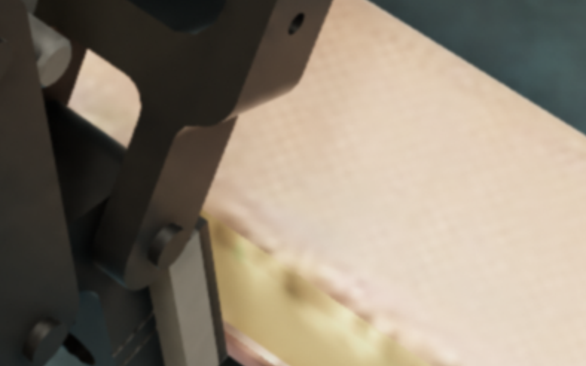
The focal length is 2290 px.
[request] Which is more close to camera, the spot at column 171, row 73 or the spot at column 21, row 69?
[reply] The spot at column 21, row 69.
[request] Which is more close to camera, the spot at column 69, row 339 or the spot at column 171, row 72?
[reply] The spot at column 171, row 72.
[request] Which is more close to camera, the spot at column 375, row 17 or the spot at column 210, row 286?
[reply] The spot at column 210, row 286.
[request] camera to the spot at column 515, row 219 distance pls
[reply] 29.7 cm.
